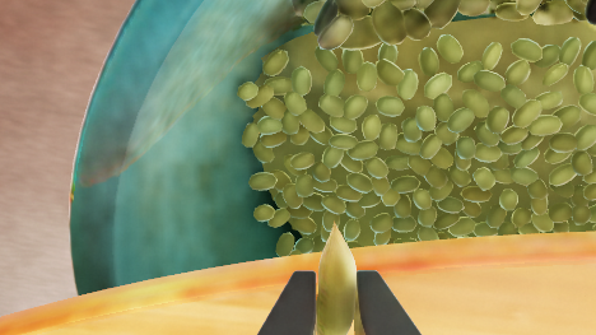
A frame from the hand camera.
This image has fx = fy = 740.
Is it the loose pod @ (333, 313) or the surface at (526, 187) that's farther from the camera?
surface at (526, 187)
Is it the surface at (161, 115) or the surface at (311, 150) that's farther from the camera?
surface at (311, 150)
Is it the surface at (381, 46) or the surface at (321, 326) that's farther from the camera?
surface at (381, 46)
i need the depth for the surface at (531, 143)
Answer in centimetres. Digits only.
34.3
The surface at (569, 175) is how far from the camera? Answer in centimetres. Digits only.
35.2
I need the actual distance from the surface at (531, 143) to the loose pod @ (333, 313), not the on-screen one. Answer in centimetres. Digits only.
23.8
